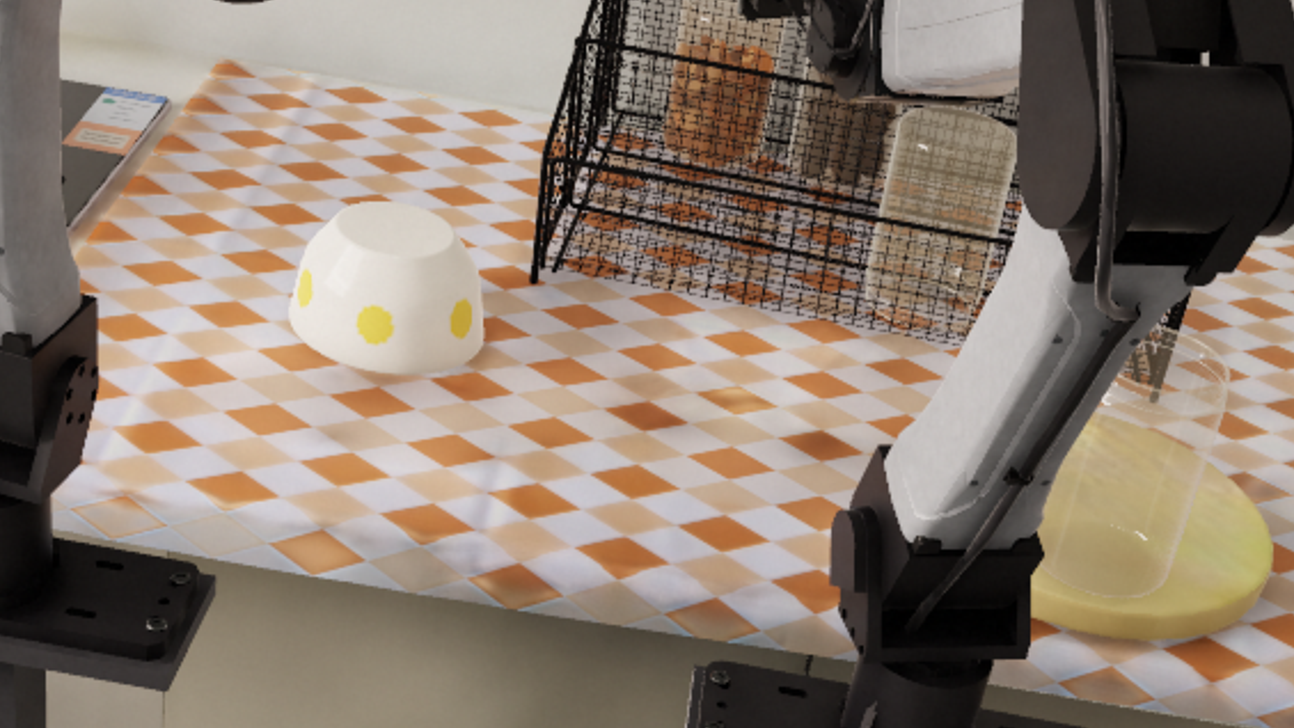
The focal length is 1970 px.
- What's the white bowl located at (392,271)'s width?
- 0.12 m
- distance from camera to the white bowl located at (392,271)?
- 1.20 m
